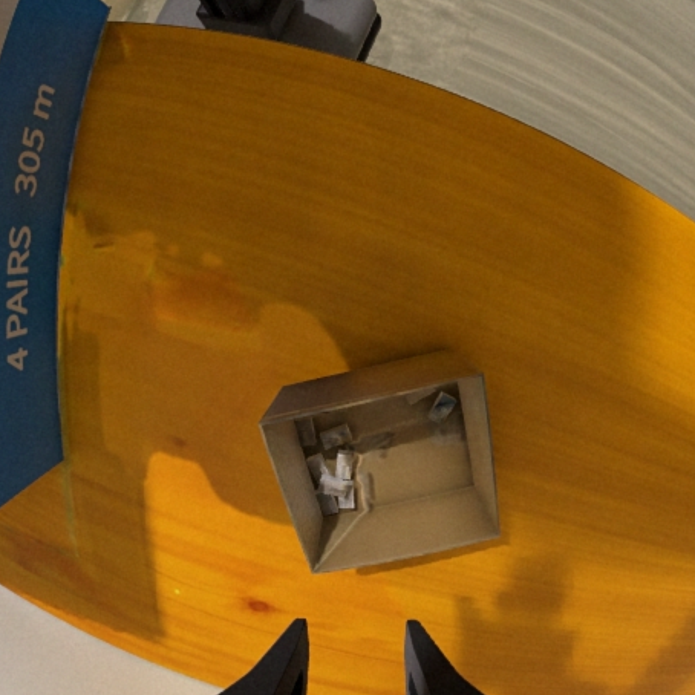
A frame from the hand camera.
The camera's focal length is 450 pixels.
- What's the depth of the point at column 407, row 528 in this frame in inches?
= 11.8
- Is the small cardboard box seen at column 409, row 515 in front of the point at column 328, row 403, as seen from the camera? (yes/no)
= no
- From this vantage point, how far off is the point at column 86, row 51 in inches?
= 10.7
- Range to the point at column 40, row 205 in inches?
= 11.0
- Camera-to-point at column 453, row 362 range in inches?
= 11.1
- Depth of the point at column 45, row 317 from the viewer in inches?
= 12.2
